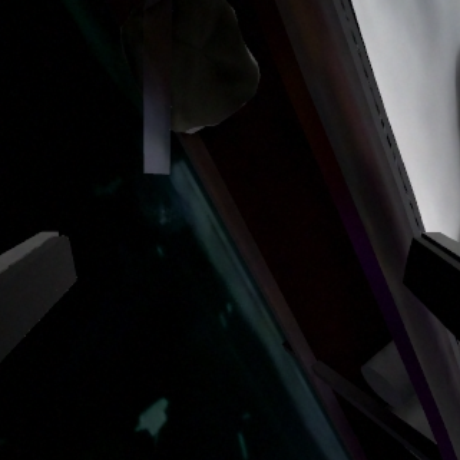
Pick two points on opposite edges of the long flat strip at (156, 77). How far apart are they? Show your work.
True size ≈ 6.1 cm
Opposite edges: (143, 77), (170, 77)
Apparent size = 170 - 143 = 27 px
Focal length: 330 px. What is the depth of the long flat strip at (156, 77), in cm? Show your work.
Distance from the camera = focal length * true size / apparent size = 330 * 6.1 / 27 = 74.6 cm
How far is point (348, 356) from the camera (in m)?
1.256
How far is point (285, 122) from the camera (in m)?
1.016
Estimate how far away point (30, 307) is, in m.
0.067
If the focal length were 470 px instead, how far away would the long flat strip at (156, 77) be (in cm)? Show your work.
Distance from the camera = focal length * true size / apparent size = 470 * 6.1 / 27 = 106.2 cm
